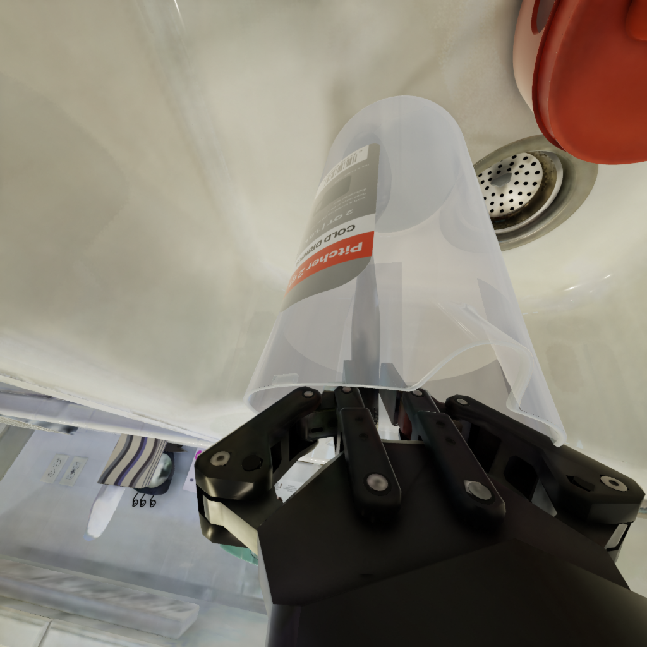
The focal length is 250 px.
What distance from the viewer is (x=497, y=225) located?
26.4cm

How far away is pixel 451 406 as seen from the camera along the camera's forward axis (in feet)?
0.372

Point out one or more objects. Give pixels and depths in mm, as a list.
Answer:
- clear container (423, 243): 88 mm

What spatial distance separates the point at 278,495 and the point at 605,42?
0.785m

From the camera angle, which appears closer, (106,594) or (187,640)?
(187,640)

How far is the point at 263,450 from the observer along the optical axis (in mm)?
81

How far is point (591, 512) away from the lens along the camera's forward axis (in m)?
0.069

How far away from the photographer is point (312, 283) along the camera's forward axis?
0.096 metres

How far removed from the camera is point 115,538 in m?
1.035

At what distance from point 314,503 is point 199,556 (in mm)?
1368

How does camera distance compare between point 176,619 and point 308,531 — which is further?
point 176,619

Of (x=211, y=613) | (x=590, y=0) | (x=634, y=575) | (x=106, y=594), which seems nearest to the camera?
(x=590, y=0)

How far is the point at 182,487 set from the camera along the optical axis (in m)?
1.120

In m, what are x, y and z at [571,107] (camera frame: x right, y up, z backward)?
(0.119, 0.104, -0.121)

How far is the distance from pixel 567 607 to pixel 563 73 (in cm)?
18.2

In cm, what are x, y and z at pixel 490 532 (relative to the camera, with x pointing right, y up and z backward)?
(4.0, -5.0, -6.0)

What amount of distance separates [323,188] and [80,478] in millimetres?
1692

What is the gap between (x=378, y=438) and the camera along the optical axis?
0.082m
